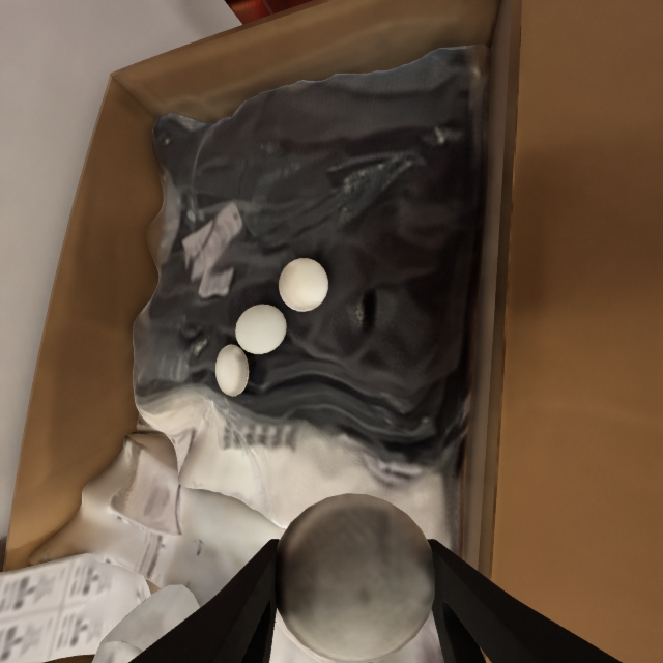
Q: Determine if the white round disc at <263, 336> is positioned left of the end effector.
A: yes
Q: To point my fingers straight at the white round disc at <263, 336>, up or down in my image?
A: Go up to aim at the white round disc at <263, 336>.
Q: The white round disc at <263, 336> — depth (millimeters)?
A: Roughly 251 mm.
